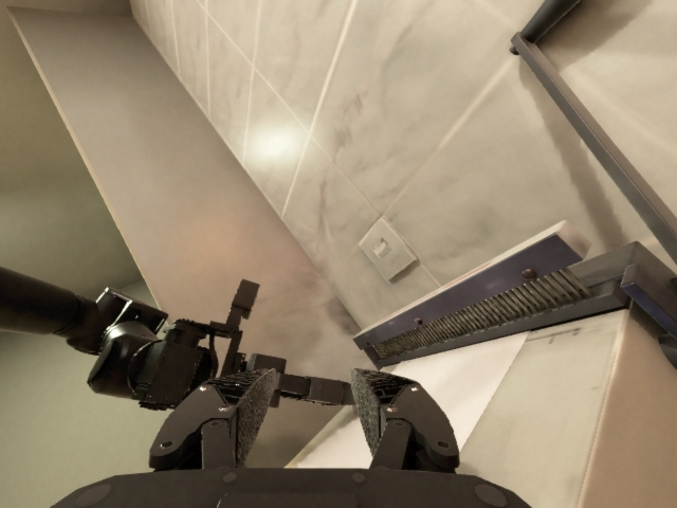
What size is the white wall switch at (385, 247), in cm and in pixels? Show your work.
Actual size ≈ 11.6 cm
Edge pixels: (370, 230), (404, 269)
Apparent size = √((404 - 370)² + (269 - 230)²) = 52 px
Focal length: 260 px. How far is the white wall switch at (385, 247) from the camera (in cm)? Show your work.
Depth = focal length · actual size / apparent size = 260 · 11.6 / 52 = 58.0 cm
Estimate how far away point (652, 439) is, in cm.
13.2
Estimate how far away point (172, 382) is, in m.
0.293
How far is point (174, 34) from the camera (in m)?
0.984
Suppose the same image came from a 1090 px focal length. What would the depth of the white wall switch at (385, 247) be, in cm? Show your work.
Depth = focal length · actual size / apparent size = 1090 · 11.6 / 52 = 243.2 cm
